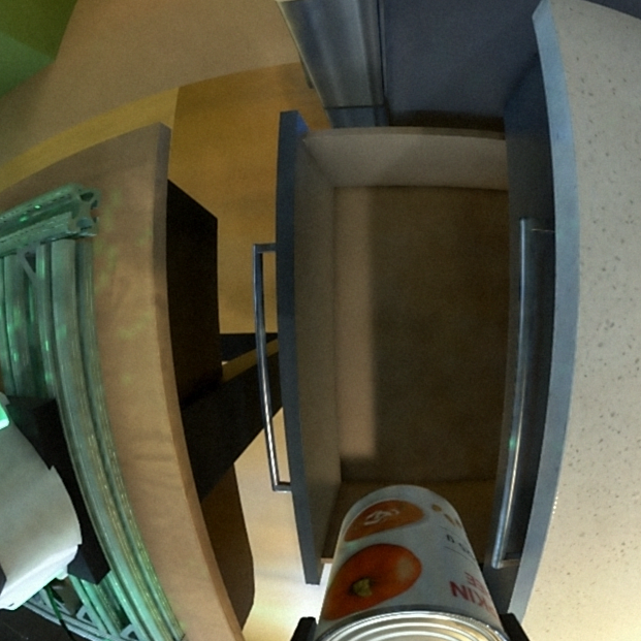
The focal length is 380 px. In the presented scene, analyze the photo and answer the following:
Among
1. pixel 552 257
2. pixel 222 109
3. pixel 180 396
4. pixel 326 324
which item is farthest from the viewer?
pixel 222 109

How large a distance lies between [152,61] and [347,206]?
3.999 feet

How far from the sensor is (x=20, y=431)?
236 mm

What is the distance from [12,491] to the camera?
19.8cm

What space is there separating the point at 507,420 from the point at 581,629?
250 mm

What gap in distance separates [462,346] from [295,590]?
1282mm

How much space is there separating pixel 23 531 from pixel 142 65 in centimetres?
162.6

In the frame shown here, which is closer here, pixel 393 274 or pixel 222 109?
pixel 393 274

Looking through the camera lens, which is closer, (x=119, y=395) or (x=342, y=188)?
(x=119, y=395)

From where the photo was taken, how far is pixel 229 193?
1.156 meters

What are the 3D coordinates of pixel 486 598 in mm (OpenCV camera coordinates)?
(56, 100, 99)

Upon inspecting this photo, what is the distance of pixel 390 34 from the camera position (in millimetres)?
262

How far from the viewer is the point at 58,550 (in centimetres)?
21.9

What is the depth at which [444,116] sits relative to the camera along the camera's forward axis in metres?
0.430

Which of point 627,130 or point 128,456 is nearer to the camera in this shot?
point 627,130

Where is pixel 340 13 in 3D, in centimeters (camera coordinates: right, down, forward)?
(0.2, -27.5, 26.2)

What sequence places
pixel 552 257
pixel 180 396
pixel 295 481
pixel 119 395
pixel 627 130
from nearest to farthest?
pixel 627 130, pixel 552 257, pixel 119 395, pixel 180 396, pixel 295 481

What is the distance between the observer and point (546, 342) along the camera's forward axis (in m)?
0.277

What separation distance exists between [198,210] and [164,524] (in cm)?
31.6

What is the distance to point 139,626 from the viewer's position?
275 mm

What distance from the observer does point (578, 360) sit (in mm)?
188

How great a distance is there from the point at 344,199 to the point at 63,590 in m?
0.777

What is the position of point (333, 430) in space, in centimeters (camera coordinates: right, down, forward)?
(2.2, 20.6, 68.6)
